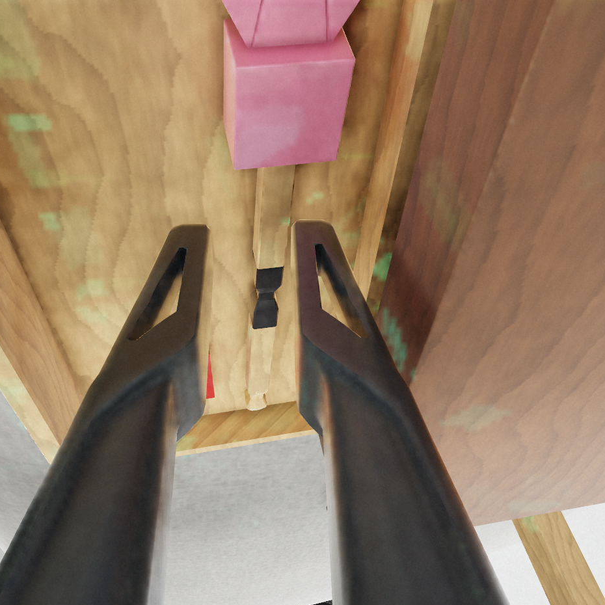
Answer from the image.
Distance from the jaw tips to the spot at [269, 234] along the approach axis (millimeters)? Roughly 12 mm
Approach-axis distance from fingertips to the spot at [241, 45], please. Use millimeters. Roughly 6 mm
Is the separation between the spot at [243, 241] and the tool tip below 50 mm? Yes
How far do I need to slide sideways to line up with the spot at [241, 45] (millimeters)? 3 mm to the left
